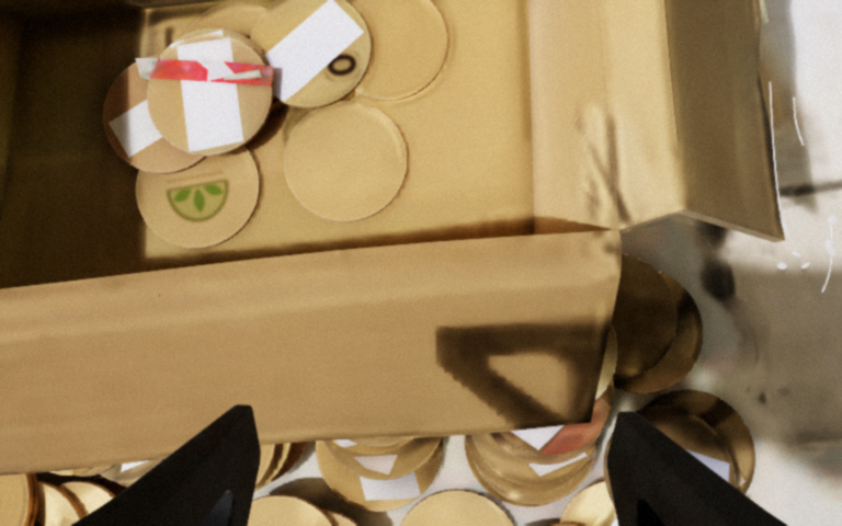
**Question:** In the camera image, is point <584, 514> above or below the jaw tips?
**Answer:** below

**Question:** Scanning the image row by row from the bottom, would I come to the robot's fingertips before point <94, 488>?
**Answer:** no

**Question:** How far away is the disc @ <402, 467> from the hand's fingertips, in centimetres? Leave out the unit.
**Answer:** 13.9

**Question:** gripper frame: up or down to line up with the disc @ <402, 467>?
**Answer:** down

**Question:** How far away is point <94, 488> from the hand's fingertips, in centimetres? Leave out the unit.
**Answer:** 19.6

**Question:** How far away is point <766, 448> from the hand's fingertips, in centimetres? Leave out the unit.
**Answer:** 20.9

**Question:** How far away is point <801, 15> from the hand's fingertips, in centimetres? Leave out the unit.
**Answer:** 28.2

